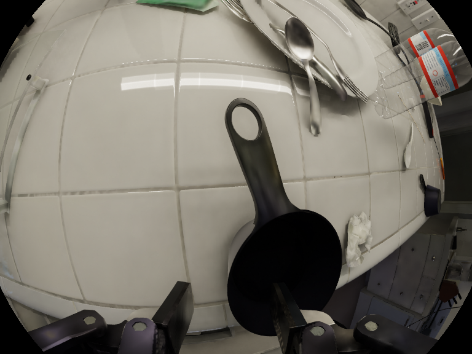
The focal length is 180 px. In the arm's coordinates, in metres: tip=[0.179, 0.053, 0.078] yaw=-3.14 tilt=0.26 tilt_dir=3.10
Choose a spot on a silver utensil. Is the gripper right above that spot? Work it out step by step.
Silver utensil: at (324, 70)
Spot straight below the gripper: (229, 292)
Offset right in the image ≈ 0.100 m
Offset up in the image ≈ 0.174 m
Image right, in the arm's axes = (cos(yaw), sin(yaw)) = (cos(-3.14), sin(-3.14)) = (-1.000, -0.002)
Image up, in the arm's axes = (-sin(yaw), cos(yaw)) = (0.002, -1.000)
Move = offset right * image right + offset up * image up = 0.100 * (-1.000, -0.002) + 0.174 * (0.002, -1.000) = (-0.100, -0.174) m
Goal = tip + move = (0.179, 0.053) + (-0.100, -0.174) = (0.079, -0.121) m
Distance to move = sqrt((-0.100)^2 + (-0.174)^2) = 0.201 m
Lined up (within 0.02 m)? 0.201 >= 0.02, so no
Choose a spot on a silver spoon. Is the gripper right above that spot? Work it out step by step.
Silver spoon: at (302, 51)
Spot straight below the gripper: (229, 292)
Offset right in the image ≈ 0.076 m
Offset up in the image ≈ 0.191 m
Image right, in the arm's axes = (cos(yaw), sin(yaw)) = (cos(-3.14), sin(-3.14)) = (-1.000, -0.002)
Image up, in the arm's axes = (-sin(yaw), cos(yaw)) = (0.002, -1.000)
Move = offset right * image right + offset up * image up = 0.076 * (-1.000, -0.002) + 0.191 * (0.002, -1.000) = (-0.076, -0.191) m
Goal = tip + move = (0.179, 0.053) + (-0.076, -0.191) = (0.103, -0.138) m
Distance to move = sqrt((-0.076)^2 + (-0.191)^2) = 0.206 m
Lined up (within 0.02 m)? 0.206 >= 0.02, so no
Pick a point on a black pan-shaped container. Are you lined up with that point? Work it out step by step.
Black pan-shaped container: at (300, 251)
Spot straight below the gripper: (229, 292)
Offset right in the image ≈ 0.069 m
Offset up in the image ≈ 0.006 m
Image right, in the arm's axes = (cos(yaw), sin(yaw)) = (cos(-3.14), sin(-3.14)) = (-1.000, -0.002)
Image up, in the arm's axes = (-sin(yaw), cos(yaw)) = (0.002, -1.000)
Move = offset right * image right + offset up * image up = 0.069 * (-1.000, -0.002) + 0.006 * (0.002, -1.000) = (-0.069, -0.006) m
Goal = tip + move = (0.179, 0.053) + (-0.069, -0.006) = (0.110, 0.047) m
Distance to move = sqrt((-0.069)^2 + (-0.006)^2) = 0.069 m
Lined up (within 0.02 m)? 0.069 >= 0.02, so no
